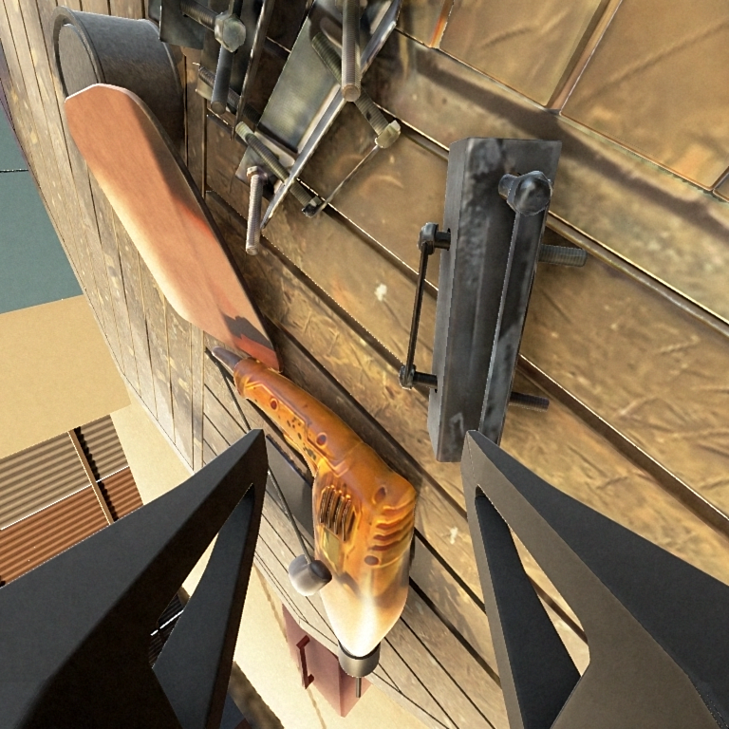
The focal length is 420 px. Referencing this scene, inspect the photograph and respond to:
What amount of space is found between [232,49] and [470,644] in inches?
16.66

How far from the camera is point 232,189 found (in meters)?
0.33

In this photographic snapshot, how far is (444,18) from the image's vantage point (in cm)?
18.0

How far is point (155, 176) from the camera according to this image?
0.939 ft

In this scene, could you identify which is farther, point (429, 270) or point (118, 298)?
point (118, 298)

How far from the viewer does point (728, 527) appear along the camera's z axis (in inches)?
7.15

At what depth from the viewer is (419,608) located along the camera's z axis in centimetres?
37.3

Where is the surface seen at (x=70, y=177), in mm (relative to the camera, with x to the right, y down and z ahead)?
(-420, -268, 598)

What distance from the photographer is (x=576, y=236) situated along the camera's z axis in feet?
0.59

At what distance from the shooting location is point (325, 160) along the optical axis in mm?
254

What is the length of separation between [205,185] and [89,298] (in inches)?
22.31

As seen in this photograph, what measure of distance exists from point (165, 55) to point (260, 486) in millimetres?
359

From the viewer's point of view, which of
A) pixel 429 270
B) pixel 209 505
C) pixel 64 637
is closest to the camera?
pixel 64 637

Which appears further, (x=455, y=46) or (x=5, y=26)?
(x=5, y=26)

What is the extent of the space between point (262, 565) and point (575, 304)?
62.9 cm

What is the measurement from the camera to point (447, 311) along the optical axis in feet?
0.62

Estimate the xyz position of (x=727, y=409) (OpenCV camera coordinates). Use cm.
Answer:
(13.9, 1.7, 16.0)
